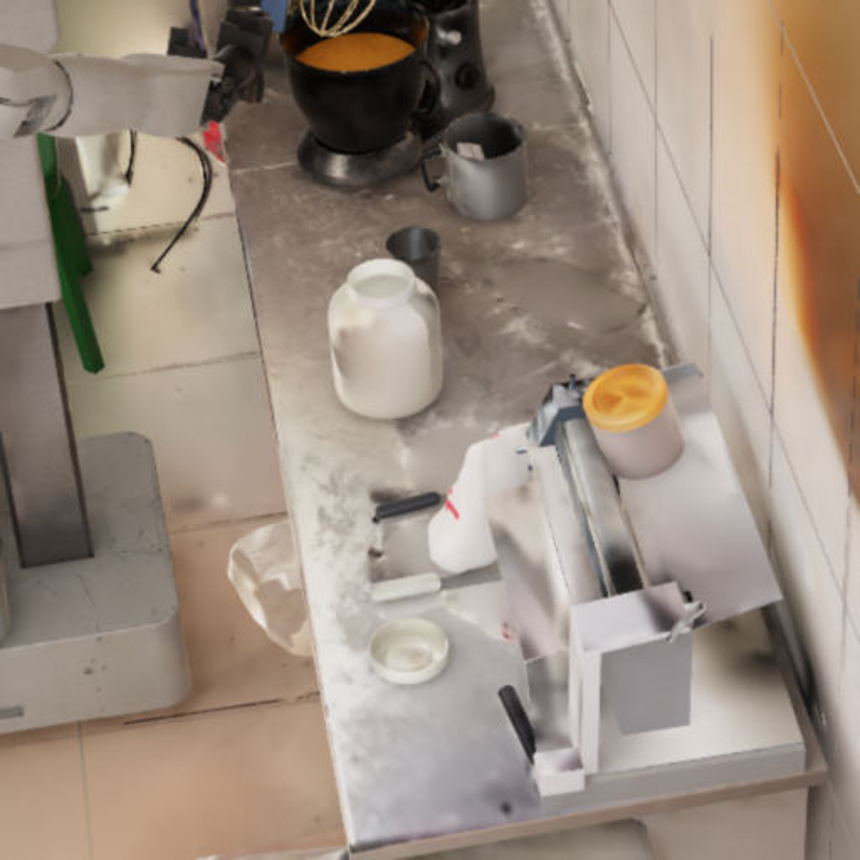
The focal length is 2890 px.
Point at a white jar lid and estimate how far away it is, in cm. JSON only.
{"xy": [398, 649], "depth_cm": 362.3}
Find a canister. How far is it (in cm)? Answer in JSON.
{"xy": [665, 442], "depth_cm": 352.5}
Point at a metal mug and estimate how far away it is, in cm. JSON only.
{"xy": [506, 183], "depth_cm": 428.7}
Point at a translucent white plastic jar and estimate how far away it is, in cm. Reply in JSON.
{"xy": [382, 350], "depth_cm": 388.7}
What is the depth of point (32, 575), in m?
4.756
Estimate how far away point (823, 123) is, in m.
2.994
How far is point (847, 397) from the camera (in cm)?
306.6
